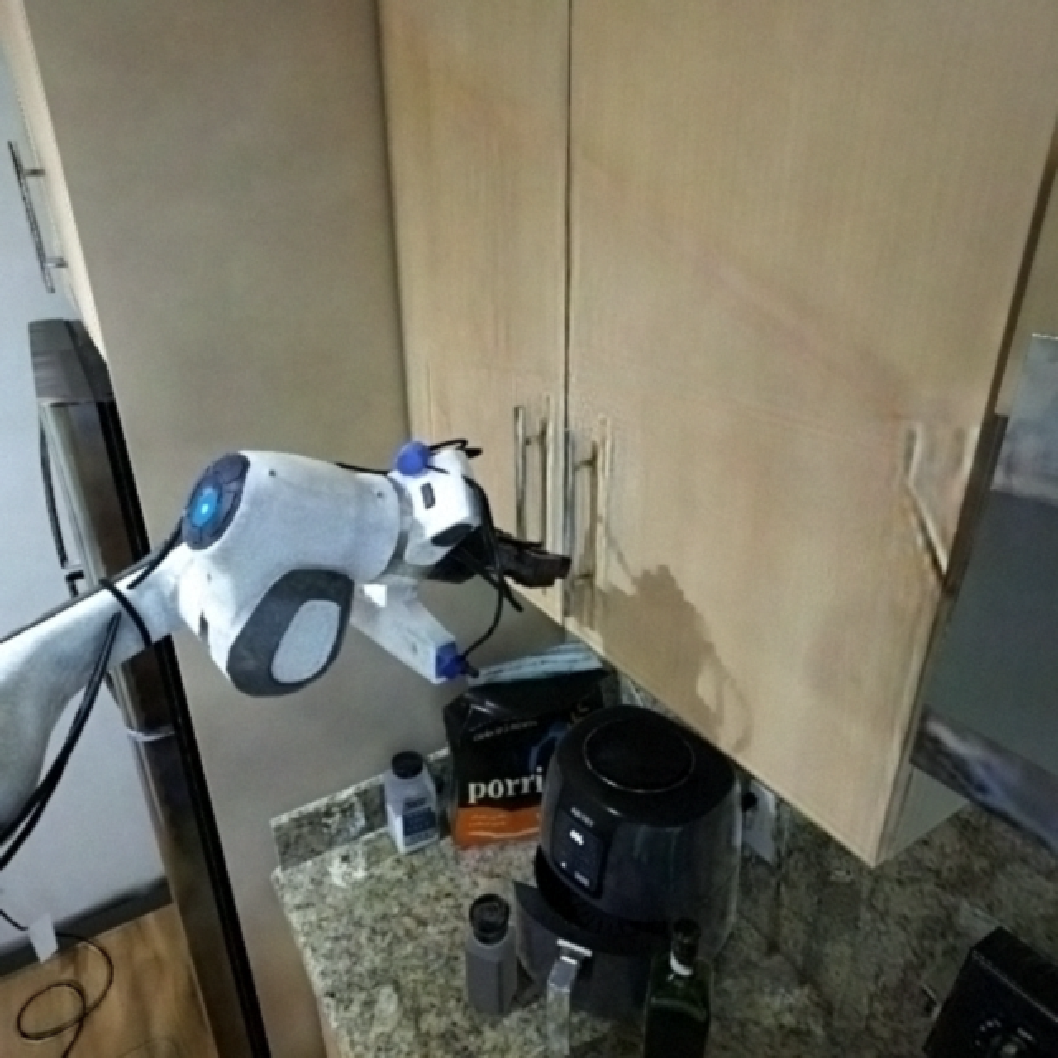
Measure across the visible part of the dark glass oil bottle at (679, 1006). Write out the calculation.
True size ≈ 7.2 cm
Opposite edges: (646, 1003), (712, 1009)
Size in pixels = √((712 − 646)² + (1009 − 1003)²) = 66 px
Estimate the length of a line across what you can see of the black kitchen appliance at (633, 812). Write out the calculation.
True size ≈ 29.8 cm
Opposite edges: (547, 771), (738, 864)
Size in pixels = √((738 − 547)² + (864 − 771)²) = 212 px
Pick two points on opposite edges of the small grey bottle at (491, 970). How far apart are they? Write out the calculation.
True size ≈ 7.3 cm
Opposite edges: (466, 972), (517, 969)
Size in pixels = √((517 − 466)² + (972 − 969)²) = 51 px
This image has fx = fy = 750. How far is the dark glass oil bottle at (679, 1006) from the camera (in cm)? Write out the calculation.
Distance = focal length × true size ÷ size in pixels = 750 × 7.2 ÷ 66 = 81.8 cm
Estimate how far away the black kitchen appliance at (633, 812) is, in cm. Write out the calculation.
Distance = focal length × true size ÷ size in pixels = 750 × 29.8 ÷ 212 = 105.4 cm
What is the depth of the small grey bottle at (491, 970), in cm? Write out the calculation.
Distance = focal length × true size ÷ size in pixels = 750 × 7.3 ÷ 51 = 107.4 cm
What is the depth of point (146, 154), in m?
0.841
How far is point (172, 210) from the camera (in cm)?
87.3
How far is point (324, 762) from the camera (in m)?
1.266
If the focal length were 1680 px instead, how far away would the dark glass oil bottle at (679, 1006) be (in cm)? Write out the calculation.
Distance = focal length × true size ÷ size in pixels = 1680 × 7.2 ÷ 66 = 183.3 cm
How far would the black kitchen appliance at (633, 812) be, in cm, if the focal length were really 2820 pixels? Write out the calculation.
Distance = focal length × true size ÷ size in pixels = 2820 × 29.8 ÷ 212 = 396.4 cm
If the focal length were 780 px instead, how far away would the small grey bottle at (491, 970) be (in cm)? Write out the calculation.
Distance = focal length × true size ÷ size in pixels = 780 × 7.3 ÷ 51 = 111.6 cm
